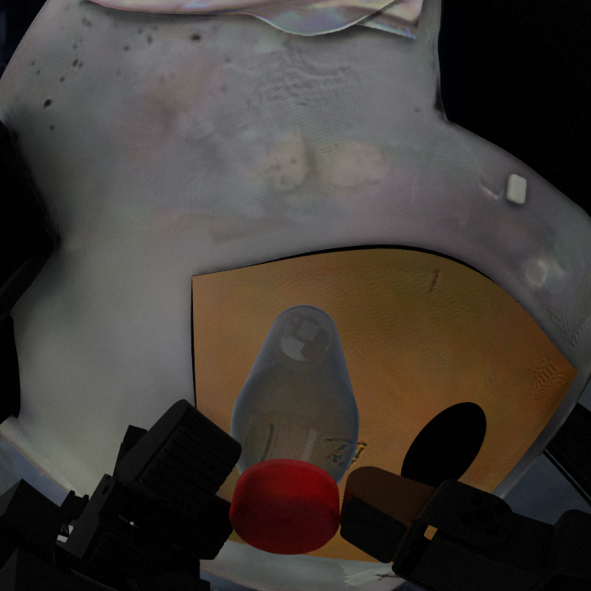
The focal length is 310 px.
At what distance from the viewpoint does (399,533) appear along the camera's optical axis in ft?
0.218

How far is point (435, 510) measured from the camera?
0.065 metres

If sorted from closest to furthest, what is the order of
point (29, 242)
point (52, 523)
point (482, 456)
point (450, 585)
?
1. point (52, 523)
2. point (450, 585)
3. point (29, 242)
4. point (482, 456)

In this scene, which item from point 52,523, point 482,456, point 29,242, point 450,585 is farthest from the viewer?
point 482,456

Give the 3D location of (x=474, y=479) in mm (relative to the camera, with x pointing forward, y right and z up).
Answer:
(360, 272, -279)

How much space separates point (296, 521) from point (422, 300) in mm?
282

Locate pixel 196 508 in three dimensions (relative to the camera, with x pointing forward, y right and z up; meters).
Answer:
(0.069, -0.027, -0.059)

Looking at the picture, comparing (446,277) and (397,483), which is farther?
(446,277)

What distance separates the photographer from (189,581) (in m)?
0.023

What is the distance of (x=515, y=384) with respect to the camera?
33.0 centimetres

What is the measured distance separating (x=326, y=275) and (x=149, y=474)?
27.6 cm

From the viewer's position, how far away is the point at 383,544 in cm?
7.1

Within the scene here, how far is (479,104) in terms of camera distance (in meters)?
0.275

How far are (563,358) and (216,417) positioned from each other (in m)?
0.485

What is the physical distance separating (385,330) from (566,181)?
32.5 centimetres

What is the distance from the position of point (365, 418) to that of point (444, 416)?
4.13 inches

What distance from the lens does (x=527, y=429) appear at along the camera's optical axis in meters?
0.341

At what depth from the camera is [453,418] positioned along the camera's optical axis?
34.6cm

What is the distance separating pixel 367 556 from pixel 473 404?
1.116 feet

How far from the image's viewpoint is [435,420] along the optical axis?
0.347m

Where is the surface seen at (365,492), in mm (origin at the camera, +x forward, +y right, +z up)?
(81, 22, -61)

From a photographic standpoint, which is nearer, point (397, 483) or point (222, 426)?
point (397, 483)

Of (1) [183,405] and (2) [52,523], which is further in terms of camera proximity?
(1) [183,405]
